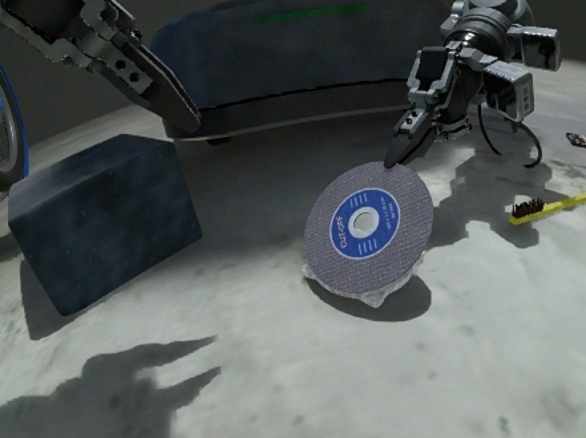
> is the grey grinding disc at pixel [379, 264] closer than 19 inches to the camera
Return a boolean.
true
> For this image, determine the depth of the yellow brush at pixel [525, 214]. I need it in inches. Leave out the unit.
11.7
> I'd like the distance from the camera to the spot at pixel [25, 147]. I need it in inches. Leave out the unit.
45.2
> Can you tell me which is farther away, the spot at pixel [17, 25] or the spot at pixel [368, 189]?
spot at pixel [368, 189]
> If you stretched a string from the spot at pixel [132, 92] straight to the grey grinding disc at pixel [379, 264], how long would it be (inches)? Leave out the unit.
7.1
